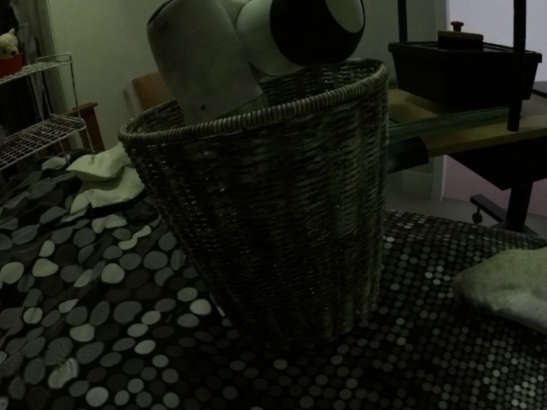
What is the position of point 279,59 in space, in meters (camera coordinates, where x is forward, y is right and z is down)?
(0.353, 0.005, -0.145)

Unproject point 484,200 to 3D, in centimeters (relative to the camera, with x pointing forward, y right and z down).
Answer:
(168.8, 106.5, -2.4)

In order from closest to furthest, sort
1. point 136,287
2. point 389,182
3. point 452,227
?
point 136,287 < point 452,227 < point 389,182

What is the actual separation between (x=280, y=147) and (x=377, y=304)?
287 mm

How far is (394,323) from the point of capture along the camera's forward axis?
1.368 ft

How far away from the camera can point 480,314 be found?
39.2 cm

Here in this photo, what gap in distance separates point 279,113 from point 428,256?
36.7cm

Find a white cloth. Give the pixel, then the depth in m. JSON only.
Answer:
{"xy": [110, 177], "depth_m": 0.813}

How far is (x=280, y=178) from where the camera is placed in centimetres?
27.0

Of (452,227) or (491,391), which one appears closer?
(491,391)

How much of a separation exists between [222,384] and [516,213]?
156.7cm

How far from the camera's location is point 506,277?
36.6cm

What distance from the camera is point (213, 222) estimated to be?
0.301 meters

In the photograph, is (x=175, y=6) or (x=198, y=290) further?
(x=198, y=290)

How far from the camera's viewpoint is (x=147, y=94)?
2.059 metres

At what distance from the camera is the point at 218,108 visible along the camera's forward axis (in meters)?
0.339

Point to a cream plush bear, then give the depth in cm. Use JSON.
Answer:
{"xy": [0, 46], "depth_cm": 69.5}

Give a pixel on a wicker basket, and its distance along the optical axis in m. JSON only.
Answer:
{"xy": [357, 231], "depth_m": 0.332}

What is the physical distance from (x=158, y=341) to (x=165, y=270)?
153 millimetres

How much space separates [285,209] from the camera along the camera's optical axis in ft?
0.935
